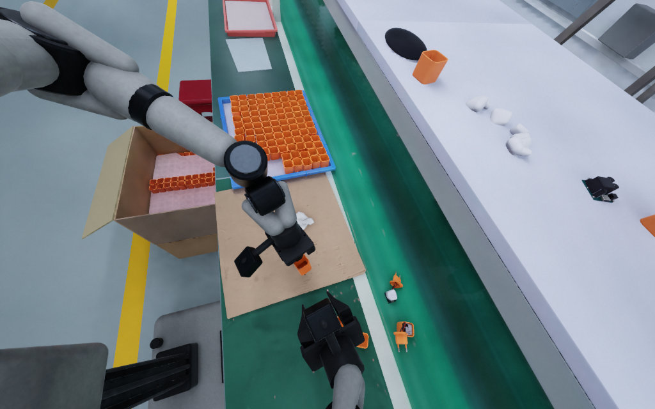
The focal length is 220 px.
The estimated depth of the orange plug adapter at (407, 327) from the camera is 56.4 cm.
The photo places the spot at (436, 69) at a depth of 32.8 cm.
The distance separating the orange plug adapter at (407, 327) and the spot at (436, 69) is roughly 56.8 cm.
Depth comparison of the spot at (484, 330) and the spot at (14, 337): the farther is the spot at (14, 337).
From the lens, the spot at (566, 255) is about 22.3 cm away.
